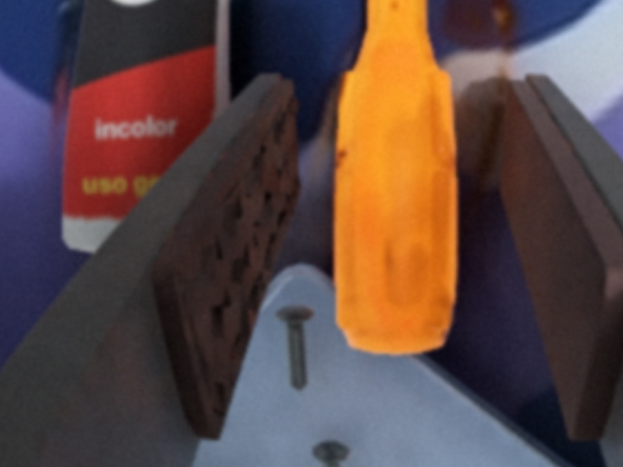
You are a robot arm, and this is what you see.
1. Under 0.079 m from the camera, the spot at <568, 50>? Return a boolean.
False
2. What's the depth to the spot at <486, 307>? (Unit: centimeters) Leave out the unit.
11
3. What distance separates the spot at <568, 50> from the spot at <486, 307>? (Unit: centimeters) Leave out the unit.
5
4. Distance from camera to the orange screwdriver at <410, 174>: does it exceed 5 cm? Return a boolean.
True
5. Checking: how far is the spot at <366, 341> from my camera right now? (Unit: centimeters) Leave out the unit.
9
